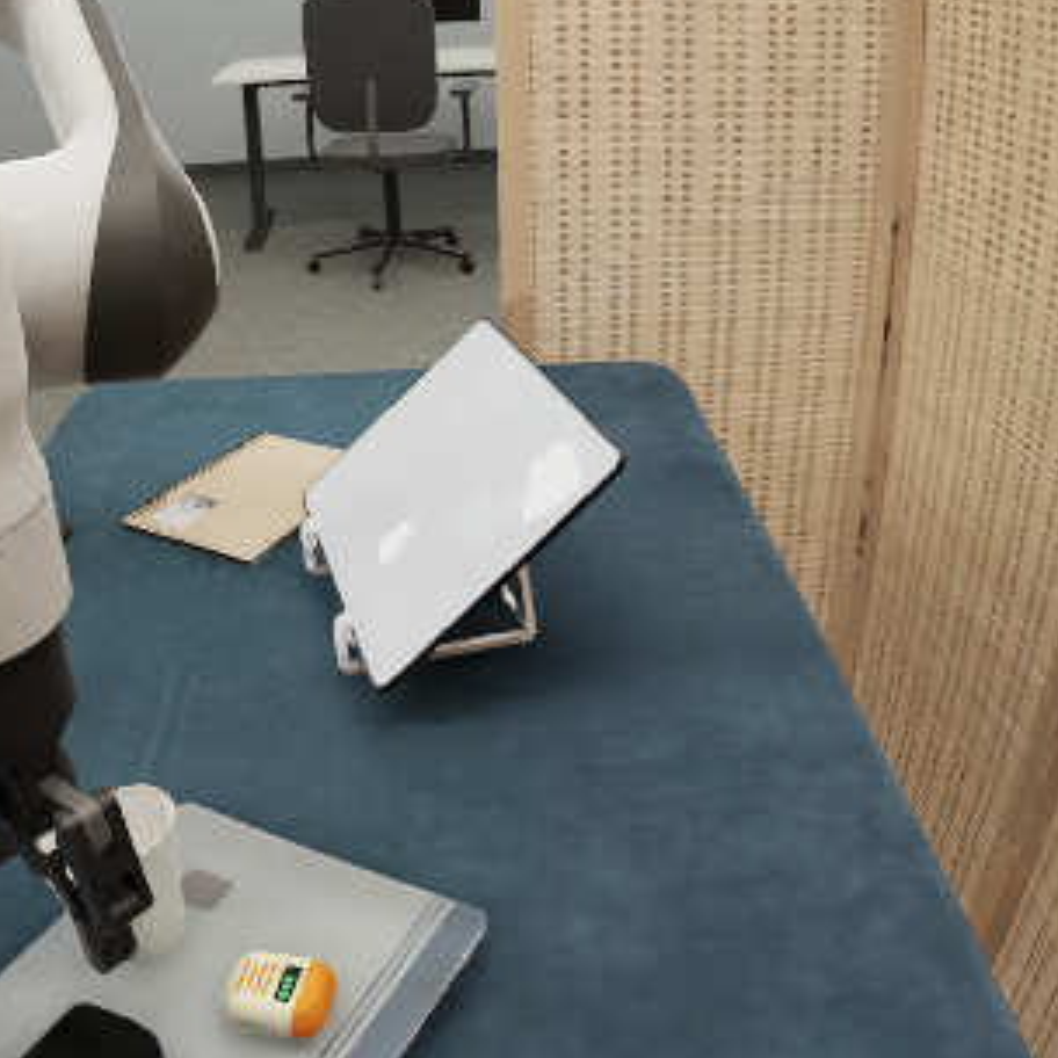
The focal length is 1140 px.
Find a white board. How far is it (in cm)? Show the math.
Pixel: (461, 440)
Edges: (341, 603), (558, 386)
Size in pixels = √((558 − 341)² + (603 − 386)²) = 307 px
True size ≈ 22.0 cm
Depth = focal length × true size ÷ size in pixels = 1140 × 22.0 ÷ 307 = 81.7 cm
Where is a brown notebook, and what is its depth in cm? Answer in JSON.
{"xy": [266, 485], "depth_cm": 106.0}
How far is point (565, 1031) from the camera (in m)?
0.513
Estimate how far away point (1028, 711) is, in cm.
111.2
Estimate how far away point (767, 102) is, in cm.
127.4
